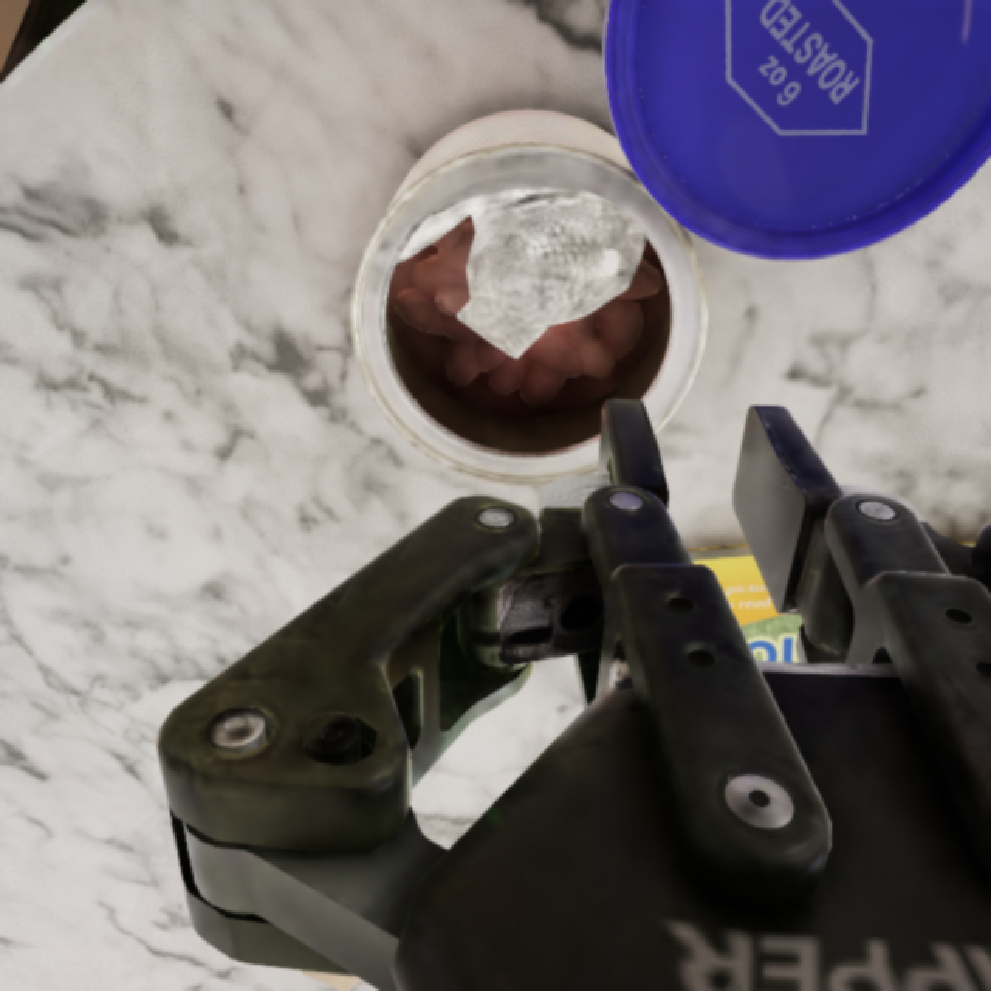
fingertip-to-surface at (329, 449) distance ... 0.160 metres.
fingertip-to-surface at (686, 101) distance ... 0.074 metres.
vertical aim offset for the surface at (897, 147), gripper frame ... 0.047 metres up.
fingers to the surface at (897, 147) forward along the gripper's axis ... 0.049 metres.
